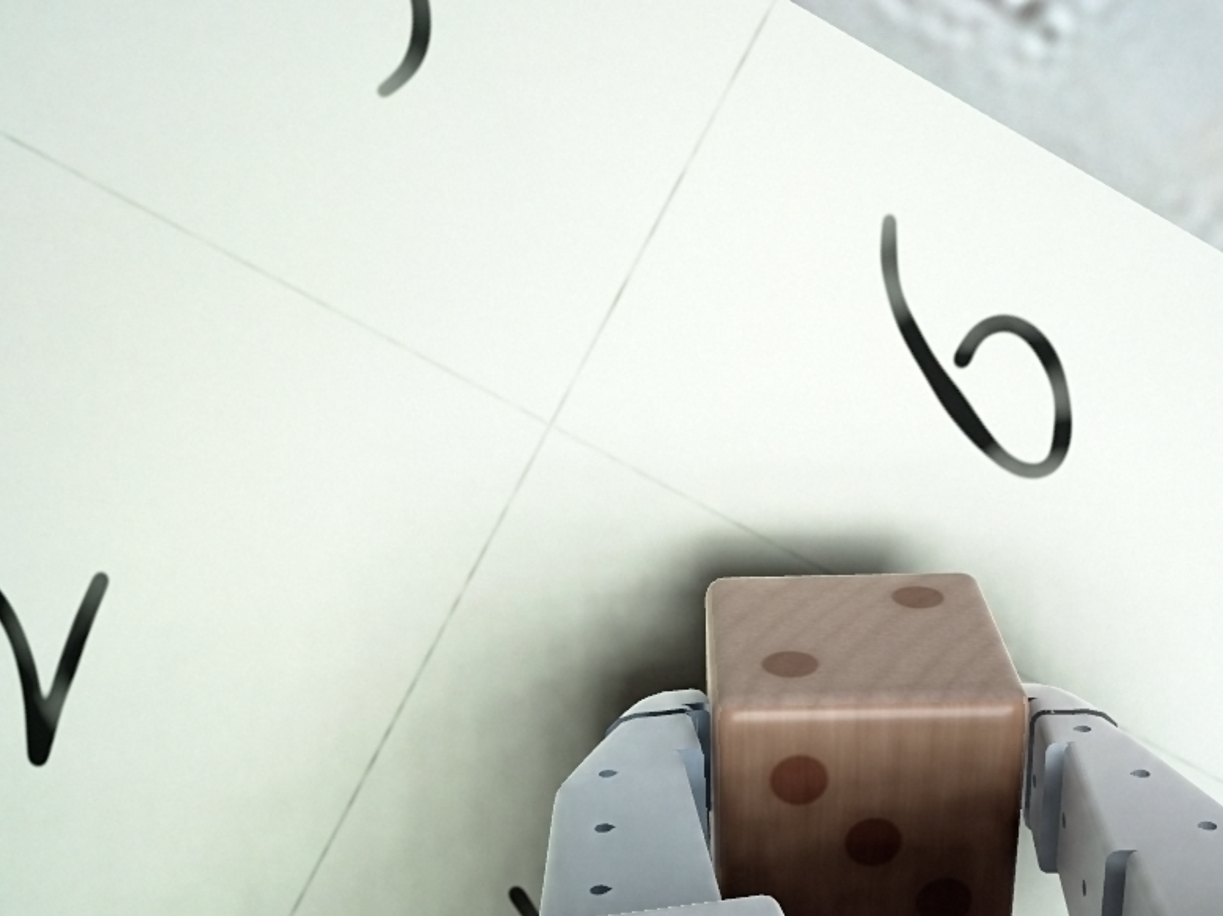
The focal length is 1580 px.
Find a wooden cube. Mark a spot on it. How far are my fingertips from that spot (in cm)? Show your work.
Where the fingertips would meet: at (864, 714), depth ≈ 16.5 cm
Wooden cube: at (887, 830), depth ≈ 14.9 cm
Ahead = object depth - fingertip depth = 14.9 - 16.5 = -1.6 cm
Right of the fingertips ≈ 0.1 cm
Down from the fingertips ≈ 1.0 cm
Straight-line distance = √(ahead² + right² + down²) = √((-1.6)² + 0.1² + 1.0²) = 1.9 cm
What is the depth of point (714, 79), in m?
0.19
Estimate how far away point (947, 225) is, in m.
0.19
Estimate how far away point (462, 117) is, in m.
0.19
